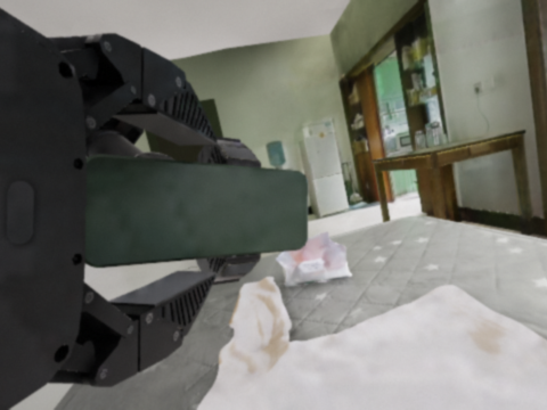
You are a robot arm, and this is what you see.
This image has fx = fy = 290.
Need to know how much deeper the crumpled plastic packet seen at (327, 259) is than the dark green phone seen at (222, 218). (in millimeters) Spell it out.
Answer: Two hundred fifty-eight millimetres
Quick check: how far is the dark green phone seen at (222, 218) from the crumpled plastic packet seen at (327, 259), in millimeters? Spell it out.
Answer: Two hundred ninety-eight millimetres
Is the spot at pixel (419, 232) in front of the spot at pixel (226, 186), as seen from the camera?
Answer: No
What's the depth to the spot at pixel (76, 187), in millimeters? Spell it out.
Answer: Seventy-eight millimetres
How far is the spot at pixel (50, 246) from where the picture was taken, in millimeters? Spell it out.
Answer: Seventy-one millimetres
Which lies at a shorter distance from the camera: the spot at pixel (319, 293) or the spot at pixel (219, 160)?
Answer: The spot at pixel (219, 160)
